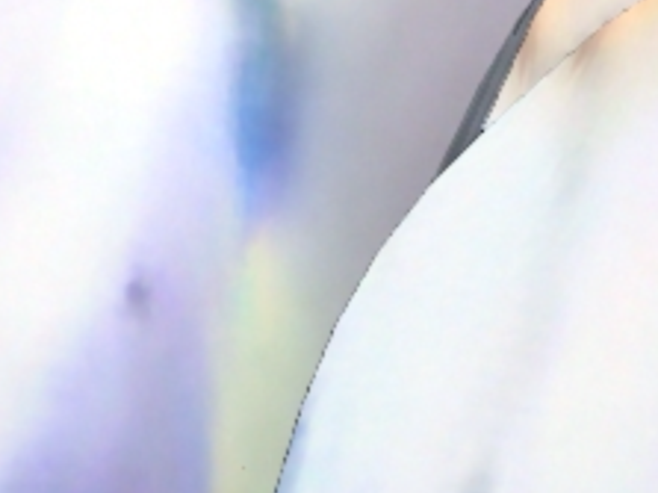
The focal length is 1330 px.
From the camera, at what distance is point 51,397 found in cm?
24.2

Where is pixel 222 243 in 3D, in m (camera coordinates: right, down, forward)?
(-0.021, -0.001, 0.262)

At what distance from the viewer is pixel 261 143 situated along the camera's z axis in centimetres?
26.9

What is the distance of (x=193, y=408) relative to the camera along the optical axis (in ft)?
0.832

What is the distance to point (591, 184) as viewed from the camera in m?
0.242

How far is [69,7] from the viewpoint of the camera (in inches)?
10.08

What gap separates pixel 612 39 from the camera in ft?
0.820

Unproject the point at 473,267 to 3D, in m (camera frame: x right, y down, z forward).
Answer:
(0.025, 0.004, 0.228)

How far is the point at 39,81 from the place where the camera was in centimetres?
25.1

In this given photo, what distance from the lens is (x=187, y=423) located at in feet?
0.828

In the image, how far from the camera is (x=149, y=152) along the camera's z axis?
25.9 centimetres
